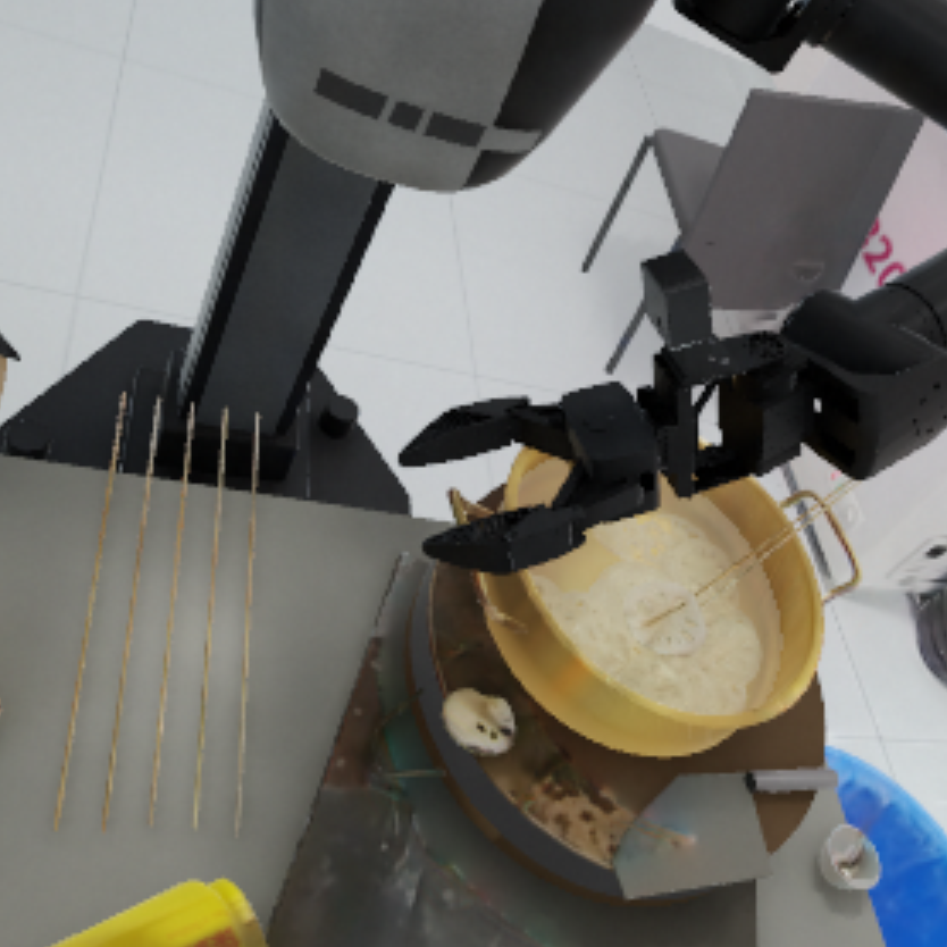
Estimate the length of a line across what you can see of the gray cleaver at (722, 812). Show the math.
Real span ≈ 8.4 cm
Edge pixels: (717, 773), (733, 881)
Span in pixels = √((733 − 717)² + (881 − 773)²) = 109 px
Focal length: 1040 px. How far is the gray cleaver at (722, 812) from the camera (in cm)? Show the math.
Depth = focal length × real span / span in pixels = 1040 × 8.4 / 109 = 80.1 cm
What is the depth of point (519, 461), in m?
0.88
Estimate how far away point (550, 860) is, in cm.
79.5
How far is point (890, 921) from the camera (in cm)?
144.9
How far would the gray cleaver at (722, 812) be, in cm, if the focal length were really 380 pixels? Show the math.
Depth = focal length × real span / span in pixels = 380 × 8.4 / 109 = 29.3 cm
